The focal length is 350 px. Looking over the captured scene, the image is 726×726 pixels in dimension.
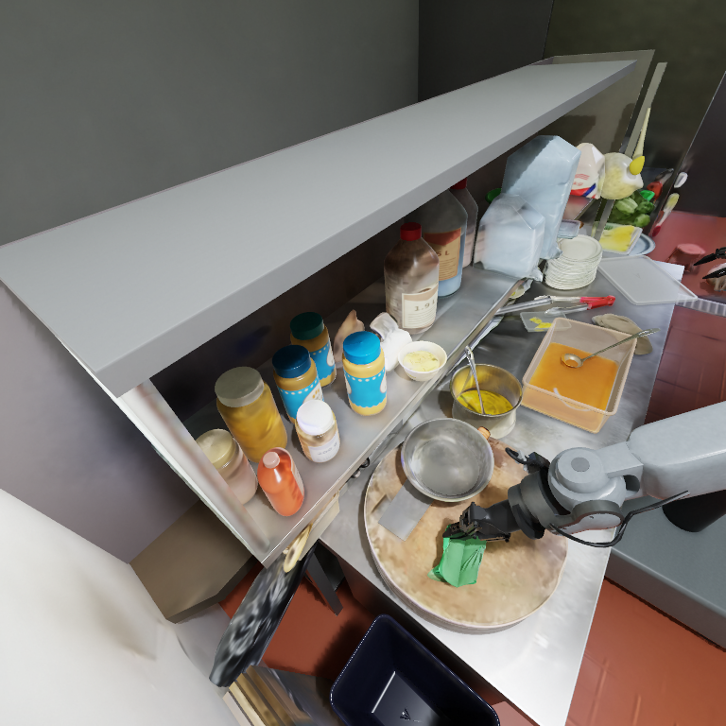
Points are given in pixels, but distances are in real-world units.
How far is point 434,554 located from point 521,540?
0.18 meters

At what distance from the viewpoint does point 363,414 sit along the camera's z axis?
0.74 m

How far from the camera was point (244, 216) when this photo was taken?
1.491 ft

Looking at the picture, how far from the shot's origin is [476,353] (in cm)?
124.9

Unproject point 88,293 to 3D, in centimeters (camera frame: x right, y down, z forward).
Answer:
(-26.6, -6.7, 33.8)

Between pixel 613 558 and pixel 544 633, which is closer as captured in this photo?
pixel 544 633

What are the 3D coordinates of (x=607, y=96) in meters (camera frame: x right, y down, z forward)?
(1.090, -1.186, 1.556)

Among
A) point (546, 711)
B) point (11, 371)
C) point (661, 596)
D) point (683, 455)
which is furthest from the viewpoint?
point (661, 596)

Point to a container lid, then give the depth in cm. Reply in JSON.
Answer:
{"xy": [636, 280], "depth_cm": 147.5}

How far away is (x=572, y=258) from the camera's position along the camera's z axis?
1387 mm

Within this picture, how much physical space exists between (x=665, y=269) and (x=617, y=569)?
1.24 meters

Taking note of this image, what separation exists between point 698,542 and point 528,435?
86.4cm

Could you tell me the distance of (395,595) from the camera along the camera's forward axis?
73.0 cm

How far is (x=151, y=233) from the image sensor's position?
1.449ft

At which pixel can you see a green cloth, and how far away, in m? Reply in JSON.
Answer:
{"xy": [461, 571], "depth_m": 0.663}

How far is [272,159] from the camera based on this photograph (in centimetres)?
66.7

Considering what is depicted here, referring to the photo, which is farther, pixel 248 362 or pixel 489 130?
pixel 248 362

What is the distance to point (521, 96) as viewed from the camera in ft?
2.97

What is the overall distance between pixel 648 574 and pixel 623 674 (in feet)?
1.15
